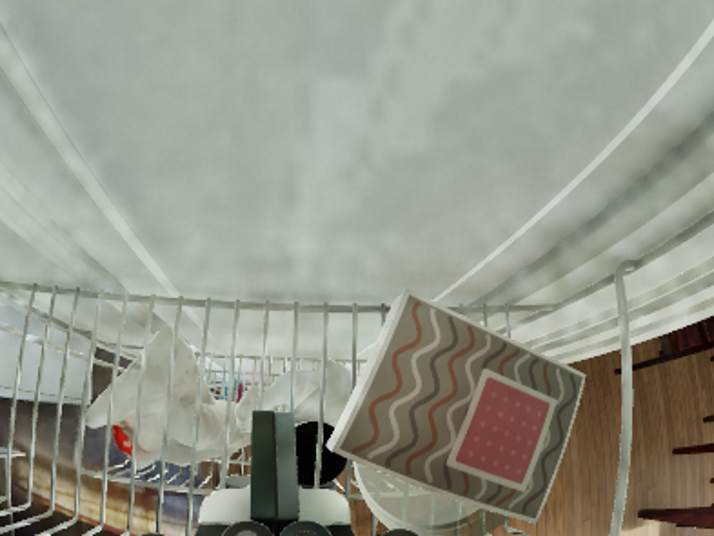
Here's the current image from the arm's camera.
From the viewpoint of this photo, the white door at [298, 106] is 70 mm away.
The range from the camera to the patterned box at [440, 436] is 139 mm.
From the look of it, point [300, 137] is 79 mm from the camera.
The range from the camera to point [338, 393] is 269 mm.
